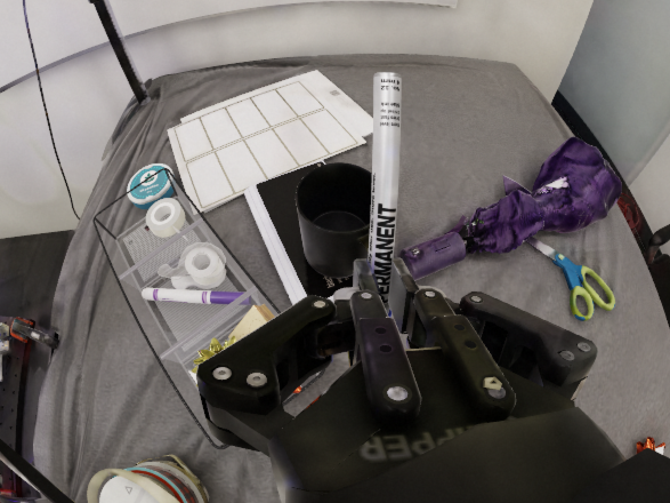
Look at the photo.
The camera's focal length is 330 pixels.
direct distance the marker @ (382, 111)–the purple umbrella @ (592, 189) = 43.0 cm
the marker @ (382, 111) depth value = 13.6 cm
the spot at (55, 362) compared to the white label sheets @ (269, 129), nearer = The spot at (55, 362)
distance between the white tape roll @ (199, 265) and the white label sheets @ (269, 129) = 26.3 cm
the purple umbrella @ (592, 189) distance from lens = 37.7 cm
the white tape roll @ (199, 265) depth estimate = 36.2 cm
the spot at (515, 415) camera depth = 6.9 cm
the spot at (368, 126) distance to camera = 51.7 cm
